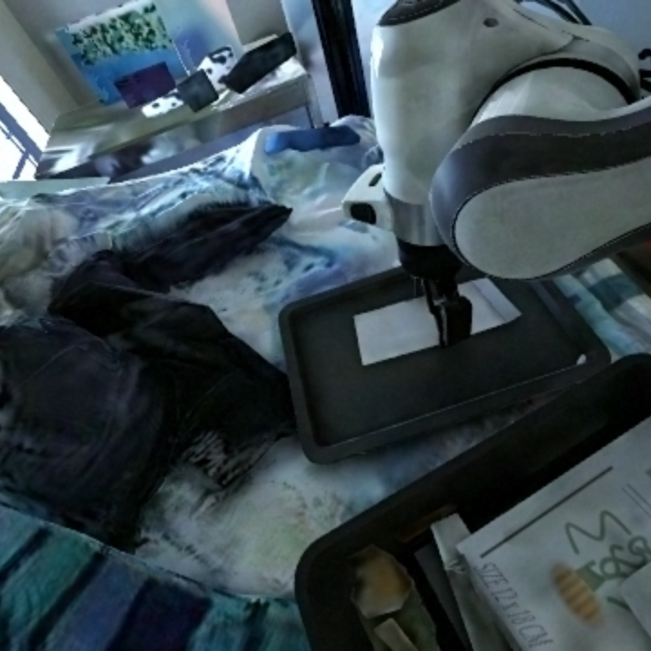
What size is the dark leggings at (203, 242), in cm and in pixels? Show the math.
True size ≈ 27.9 cm
Edge pixels: (133, 282), (273, 204)
Apparent size = √((273 - 133)² + (282 - 204)²) = 160 px
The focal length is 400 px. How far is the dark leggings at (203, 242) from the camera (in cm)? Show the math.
Distance from the camera = focal length × true size / apparent size = 400 × 27.9 / 160 = 69.8 cm
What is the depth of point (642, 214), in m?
0.184
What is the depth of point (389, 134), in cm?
29.5
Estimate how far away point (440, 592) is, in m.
0.321
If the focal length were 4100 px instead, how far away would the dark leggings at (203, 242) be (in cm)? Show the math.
Distance from the camera = focal length × true size / apparent size = 4100 × 27.9 / 160 = 714.9 cm
